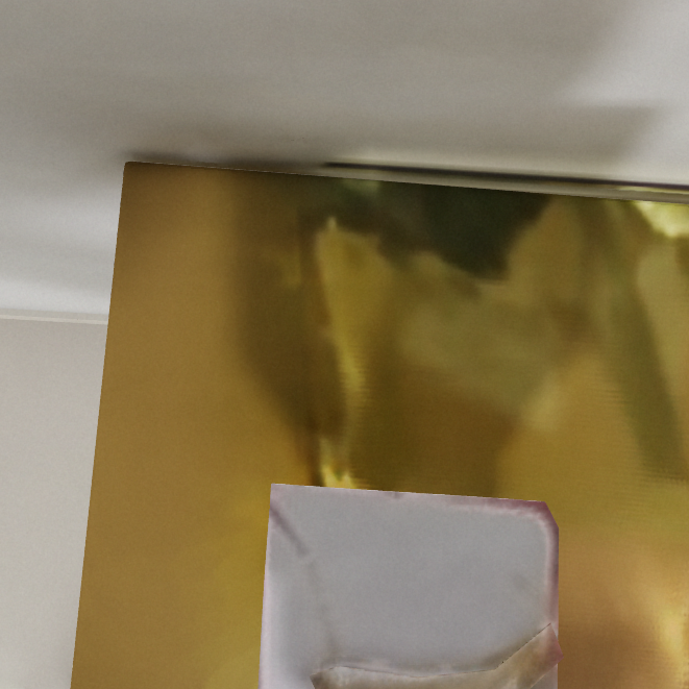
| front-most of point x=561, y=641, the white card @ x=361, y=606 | the white card @ x=361, y=606 |
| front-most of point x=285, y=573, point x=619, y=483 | point x=285, y=573 |
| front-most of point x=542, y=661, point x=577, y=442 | point x=542, y=661 |
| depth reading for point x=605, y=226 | 21 cm |
